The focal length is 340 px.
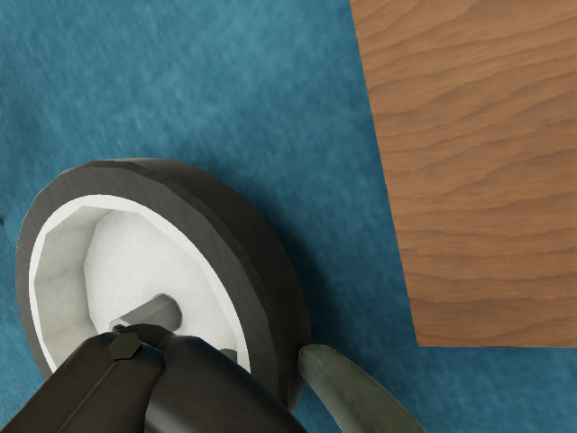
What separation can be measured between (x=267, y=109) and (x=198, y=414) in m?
0.131

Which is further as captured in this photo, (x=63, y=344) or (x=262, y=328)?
(x=63, y=344)

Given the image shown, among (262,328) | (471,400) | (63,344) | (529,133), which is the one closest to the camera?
(529,133)

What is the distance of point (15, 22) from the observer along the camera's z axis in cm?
20.7

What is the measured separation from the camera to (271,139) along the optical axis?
15.4 cm

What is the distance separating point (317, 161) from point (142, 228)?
0.083 m

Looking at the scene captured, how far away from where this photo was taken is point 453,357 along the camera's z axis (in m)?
0.140

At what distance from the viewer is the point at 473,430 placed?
0.143 meters

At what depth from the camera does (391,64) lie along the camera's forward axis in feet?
0.249

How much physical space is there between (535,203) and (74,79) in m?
0.228

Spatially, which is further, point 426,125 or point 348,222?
point 348,222

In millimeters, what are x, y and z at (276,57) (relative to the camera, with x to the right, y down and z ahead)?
(-5, -68, 145)

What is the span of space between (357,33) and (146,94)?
13.6 centimetres

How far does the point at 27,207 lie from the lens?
23.9 centimetres

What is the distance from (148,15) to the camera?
0.167 metres

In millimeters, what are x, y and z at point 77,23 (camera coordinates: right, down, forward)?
(-115, -105, 187)

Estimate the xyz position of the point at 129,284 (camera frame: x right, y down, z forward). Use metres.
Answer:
(-0.076, 0.033, 0.163)

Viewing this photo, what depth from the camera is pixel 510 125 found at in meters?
0.069

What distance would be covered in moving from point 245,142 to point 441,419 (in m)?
0.150

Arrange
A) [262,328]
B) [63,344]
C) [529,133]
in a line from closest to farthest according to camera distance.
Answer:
[529,133] < [262,328] < [63,344]

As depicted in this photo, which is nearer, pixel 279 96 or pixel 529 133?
pixel 529 133

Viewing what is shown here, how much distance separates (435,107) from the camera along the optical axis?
0.243 feet

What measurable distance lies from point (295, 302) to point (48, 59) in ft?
0.676
